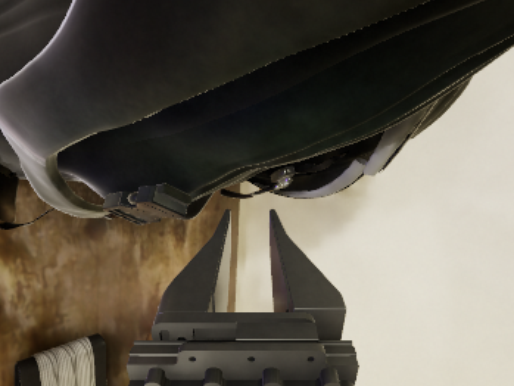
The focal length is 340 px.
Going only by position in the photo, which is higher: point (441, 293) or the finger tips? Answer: In the photo, the finger tips appear higher than point (441, 293).
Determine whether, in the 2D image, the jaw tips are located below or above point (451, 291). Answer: The jaw tips appear above point (451, 291) in the 2D image.
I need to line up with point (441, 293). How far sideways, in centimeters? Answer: Approximately 19.5 cm right.
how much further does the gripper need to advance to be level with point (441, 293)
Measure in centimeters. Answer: Point (441, 293) is 9.0 cm ahead.
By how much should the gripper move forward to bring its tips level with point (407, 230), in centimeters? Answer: Point (407, 230) is 13.9 cm ahead.
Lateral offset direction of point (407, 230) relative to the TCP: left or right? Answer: Right, I think.
